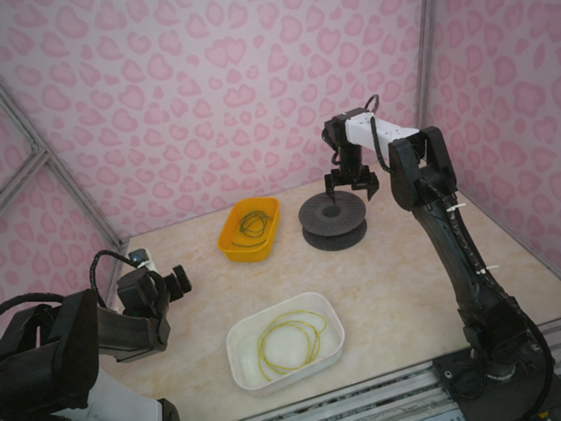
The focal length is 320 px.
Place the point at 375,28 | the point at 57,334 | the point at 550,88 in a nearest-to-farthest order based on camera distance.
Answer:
the point at 57,334 < the point at 550,88 < the point at 375,28

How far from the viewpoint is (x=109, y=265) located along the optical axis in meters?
1.156

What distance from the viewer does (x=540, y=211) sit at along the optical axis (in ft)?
2.639

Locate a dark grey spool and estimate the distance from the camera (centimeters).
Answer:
(329, 232), 89.5 centimeters

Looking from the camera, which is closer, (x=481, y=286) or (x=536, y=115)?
(x=481, y=286)

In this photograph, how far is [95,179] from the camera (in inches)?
42.09

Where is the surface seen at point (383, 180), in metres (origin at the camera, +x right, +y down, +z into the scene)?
(0.357, -0.105, 1.123)

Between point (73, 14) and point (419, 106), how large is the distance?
1.055 meters

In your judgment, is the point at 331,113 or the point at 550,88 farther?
the point at 331,113

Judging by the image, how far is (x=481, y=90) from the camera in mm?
876

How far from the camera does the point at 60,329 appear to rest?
36.4 centimetres

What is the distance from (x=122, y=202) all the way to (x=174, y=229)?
20.3cm

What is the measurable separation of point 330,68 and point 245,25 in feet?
0.942

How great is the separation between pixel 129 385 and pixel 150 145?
68.4 centimetres

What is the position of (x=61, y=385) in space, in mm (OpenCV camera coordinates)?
(-223, 178, 329)

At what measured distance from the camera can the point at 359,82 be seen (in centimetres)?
105.4

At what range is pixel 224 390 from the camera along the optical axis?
0.697 metres

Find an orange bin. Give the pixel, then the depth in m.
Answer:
(229, 226), 1.037 m

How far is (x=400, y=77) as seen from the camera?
3.509 feet
